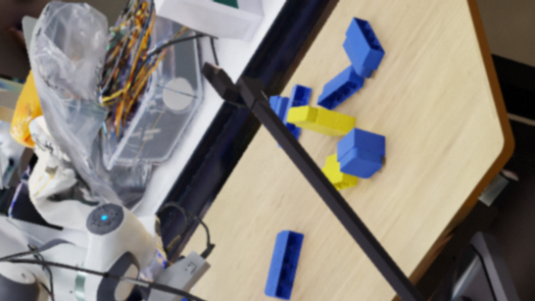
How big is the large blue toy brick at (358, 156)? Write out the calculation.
True size ≈ 8.3 cm
Edge pixels: (354, 175), (366, 130)
Size in the image = √((366 − 354)² + (175 − 130)²) = 47 px
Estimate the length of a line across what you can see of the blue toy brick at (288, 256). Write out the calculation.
True size ≈ 12.8 cm
Edge pixels: (280, 298), (294, 232)
Size in the image = √((294 − 280)² + (298 − 232)²) = 67 px
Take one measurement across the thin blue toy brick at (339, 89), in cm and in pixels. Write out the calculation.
True size ≈ 4.7 cm
Edge pixels: (331, 79), (346, 98)
Size in the image = √((346 − 331)² + (98 − 79)²) = 24 px
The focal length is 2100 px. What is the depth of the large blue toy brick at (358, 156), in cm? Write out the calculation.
Depth = focal length × true size / size in the image = 2100 × 8.3 / 47 = 370.9 cm
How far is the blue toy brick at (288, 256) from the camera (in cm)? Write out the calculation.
Depth = focal length × true size / size in the image = 2100 × 12.8 / 67 = 401.2 cm
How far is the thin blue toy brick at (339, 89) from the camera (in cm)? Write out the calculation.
Depth = focal length × true size / size in the image = 2100 × 4.7 / 24 = 411.2 cm
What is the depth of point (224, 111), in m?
4.376
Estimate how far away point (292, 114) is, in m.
3.856
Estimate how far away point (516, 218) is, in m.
4.799
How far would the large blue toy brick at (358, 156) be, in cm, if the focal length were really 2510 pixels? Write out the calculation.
Depth = focal length × true size / size in the image = 2510 × 8.3 / 47 = 443.3 cm
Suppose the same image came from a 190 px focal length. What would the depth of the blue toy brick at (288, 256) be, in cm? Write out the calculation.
Depth = focal length × true size / size in the image = 190 × 12.8 / 67 = 36.3 cm
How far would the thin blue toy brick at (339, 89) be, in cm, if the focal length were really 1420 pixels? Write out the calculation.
Depth = focal length × true size / size in the image = 1420 × 4.7 / 24 = 278.1 cm
